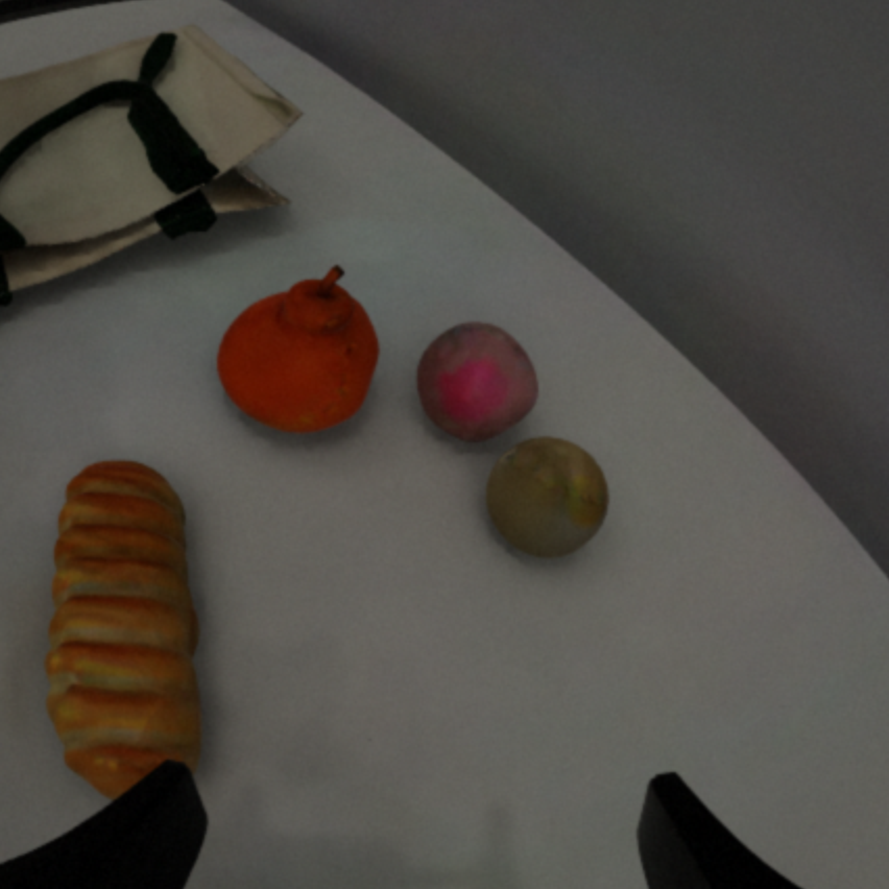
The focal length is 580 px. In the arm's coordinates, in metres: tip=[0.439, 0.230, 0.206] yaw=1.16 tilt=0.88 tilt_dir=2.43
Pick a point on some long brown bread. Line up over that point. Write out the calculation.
Long brown bread: at (140, 698)
Spot straight below the gripper: (332, 802)
Offset right in the picture: about -0.082 m
Offset up in the picture: about 0.028 m
Picture right, in the arm's axes = (cos(yaw), sin(yaw)) = (cos(1.16), sin(1.16)) = (0.399, 0.917)
Picture up, in the arm's axes = (-sin(yaw), cos(yaw)) = (-0.917, 0.399)
Move = offset right * picture right + offset up * picture up = -0.082 * (0.399, 0.917) + 0.028 * (-0.917, 0.399) = (-0.058, -0.064) m
Goal = tip + move = (0.439, 0.230) + (-0.058, -0.064) = (0.381, 0.166) m
Distance to move = sqrt((-0.058)^2 + (-0.064)^2) = 0.086 m
Already lined up (within 0.02 m)? 0.086 >= 0.02, so no
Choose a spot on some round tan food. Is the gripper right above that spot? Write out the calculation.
Round tan food: at (531, 487)
Spot straight below the gripper: (332, 802)
Offset right in the picture: about 0.080 m
Offset up in the picture: about 0.155 m
Picture right, in the arm's axes = (cos(yaw), sin(yaw)) = (cos(1.16), sin(1.16)) = (0.399, 0.917)
Picture up, in the arm's axes = (-sin(yaw), cos(yaw)) = (-0.917, 0.399)
Move = offset right * picture right + offset up * picture up = 0.080 * (0.399, 0.917) + 0.155 * (-0.917, 0.399) = (-0.110, 0.135) m
Goal = tip + move = (0.439, 0.230) + (-0.110, 0.135) = (0.329, 0.365) m
Distance to move = sqrt((-0.110)^2 + 0.135^2) = 0.174 m
Lined up (within 0.02 m)? 0.174 >= 0.02, so no
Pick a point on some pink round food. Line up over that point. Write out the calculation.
Pink round food: at (495, 393)
Spot straight below the gripper: (332, 802)
Offset right in the picture: about 0.060 m
Offset up in the picture: about 0.208 m
Picture right, in the arm's axes = (cos(yaw), sin(yaw)) = (cos(1.16), sin(1.16)) = (0.399, 0.917)
Picture up, in the arm's axes = (-sin(yaw), cos(yaw)) = (-0.917, 0.399)
Move = offset right * picture right + offset up * picture up = 0.060 * (0.399, 0.917) + 0.208 * (-0.917, 0.399) = (-0.167, 0.138) m
Goal = tip + move = (0.439, 0.230) + (-0.167, 0.138) = (0.272, 0.368) m
Distance to move = sqrt((-0.167)^2 + 0.138^2) = 0.217 m
Already lined up (within 0.02 m)? 0.217 >= 0.02, so no
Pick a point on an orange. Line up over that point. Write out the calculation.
Orange: at (326, 351)
Spot straight below the gripper: (332, 802)
Offset right in the picture: about -0.034 m
Offset up in the picture: about 0.204 m
Picture right, in the arm's axes = (cos(yaw), sin(yaw)) = (cos(1.16), sin(1.16)) = (0.399, 0.917)
Picture up, in the arm's axes = (-sin(yaw), cos(yaw)) = (-0.917, 0.399)
Move = offset right * picture right + offset up * picture up = -0.034 * (0.399, 0.917) + 0.204 * (-0.917, 0.399) = (-0.201, 0.050) m
Goal = tip + move = (0.439, 0.230) + (-0.201, 0.050) = (0.238, 0.280) m
Distance to move = sqrt((-0.201)^2 + 0.050^2) = 0.207 m
Already lined up (within 0.02 m)? 0.207 >= 0.02, so no
